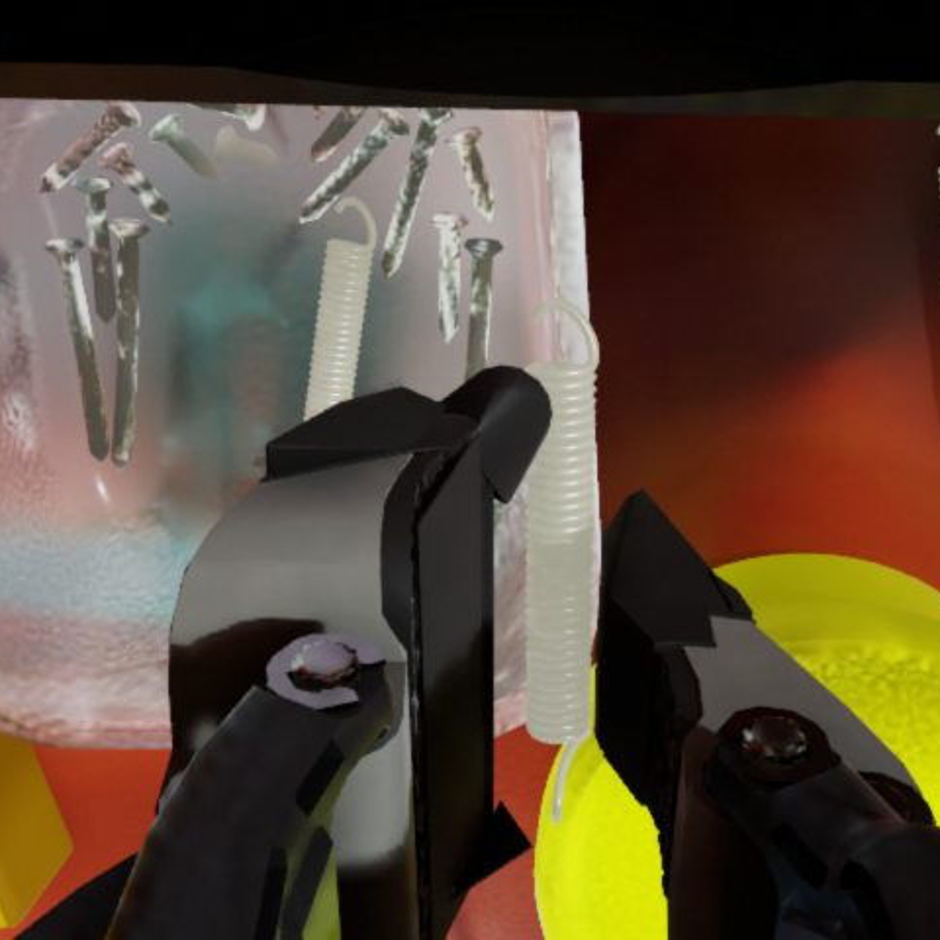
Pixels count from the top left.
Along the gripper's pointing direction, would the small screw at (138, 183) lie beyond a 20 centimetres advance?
No
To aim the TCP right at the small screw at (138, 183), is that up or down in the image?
Up
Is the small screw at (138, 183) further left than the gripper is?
Yes
